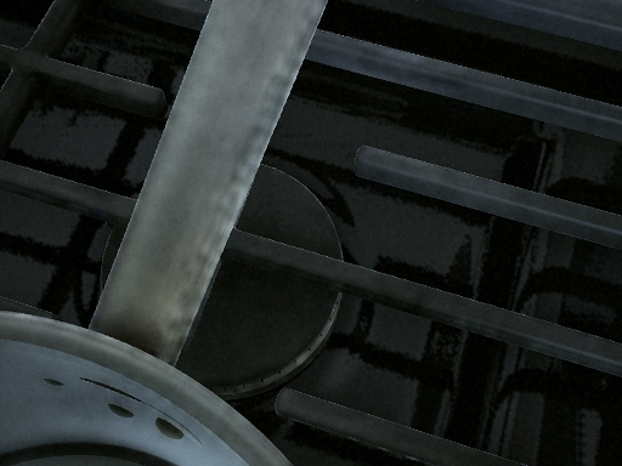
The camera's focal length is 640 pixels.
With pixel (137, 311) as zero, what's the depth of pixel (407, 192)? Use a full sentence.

Seen from the camera, pixel (407, 192) lies further off than pixel (137, 311) by about 18.3 centimetres.

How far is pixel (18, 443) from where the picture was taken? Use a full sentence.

Pixel (18, 443) lies at roughly 19.8 centimetres from the camera.

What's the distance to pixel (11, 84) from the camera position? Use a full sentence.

The depth of pixel (11, 84) is 26.6 centimetres.

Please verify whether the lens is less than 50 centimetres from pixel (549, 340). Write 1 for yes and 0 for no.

1

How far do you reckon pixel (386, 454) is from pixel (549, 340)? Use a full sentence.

Taking depth into account, pixel (386, 454) and pixel (549, 340) are 9.0 centimetres apart.

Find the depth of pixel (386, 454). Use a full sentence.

The distance from the camera to pixel (386, 454) is 27.3 centimetres.

